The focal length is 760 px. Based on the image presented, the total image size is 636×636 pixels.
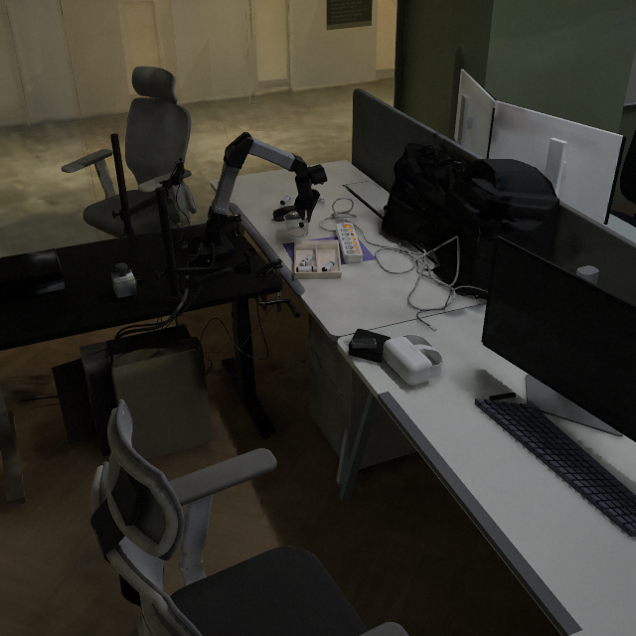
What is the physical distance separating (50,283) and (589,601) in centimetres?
203.6

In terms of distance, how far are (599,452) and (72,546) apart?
1846 millimetres

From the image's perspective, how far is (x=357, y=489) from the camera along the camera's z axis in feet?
9.762

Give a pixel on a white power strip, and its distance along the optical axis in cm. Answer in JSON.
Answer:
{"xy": [345, 233], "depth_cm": 321.4}

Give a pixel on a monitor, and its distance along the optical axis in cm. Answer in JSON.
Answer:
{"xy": [573, 325], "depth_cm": 202.9}

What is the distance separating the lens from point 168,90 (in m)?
4.059

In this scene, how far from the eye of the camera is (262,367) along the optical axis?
3692mm

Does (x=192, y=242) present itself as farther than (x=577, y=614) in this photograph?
Yes

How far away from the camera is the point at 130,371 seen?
9.480ft

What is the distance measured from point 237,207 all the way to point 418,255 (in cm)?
95.0

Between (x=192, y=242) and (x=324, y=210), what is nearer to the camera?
(x=192, y=242)

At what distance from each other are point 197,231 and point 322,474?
1.150 m

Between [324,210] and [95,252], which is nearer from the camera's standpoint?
[95,252]

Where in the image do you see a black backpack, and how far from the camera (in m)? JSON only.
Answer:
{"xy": [421, 188], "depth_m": 3.084}

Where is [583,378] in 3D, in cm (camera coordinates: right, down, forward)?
(71.9, 16.3, 205.1)

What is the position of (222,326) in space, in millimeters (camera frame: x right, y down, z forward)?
(-508, 45, 4014)

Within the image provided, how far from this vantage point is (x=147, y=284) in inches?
110.98

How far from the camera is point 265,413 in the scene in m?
3.286

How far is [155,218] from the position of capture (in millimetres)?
4169

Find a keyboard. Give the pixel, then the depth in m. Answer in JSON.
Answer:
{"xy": [525, 418], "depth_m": 2.176}

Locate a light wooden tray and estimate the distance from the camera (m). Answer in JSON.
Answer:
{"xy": [319, 250], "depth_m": 3.149}

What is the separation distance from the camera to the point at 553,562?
175.9 cm
